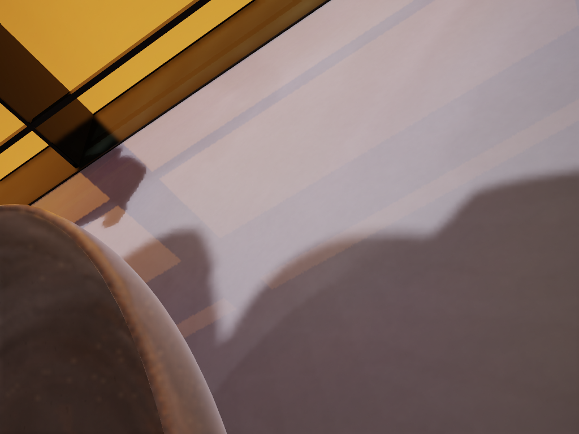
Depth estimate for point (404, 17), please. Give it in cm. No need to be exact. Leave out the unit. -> 38
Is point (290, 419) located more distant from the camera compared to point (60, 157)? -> Nope.
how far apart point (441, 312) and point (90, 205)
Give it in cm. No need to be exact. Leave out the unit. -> 36
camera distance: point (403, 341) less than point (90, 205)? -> Yep.
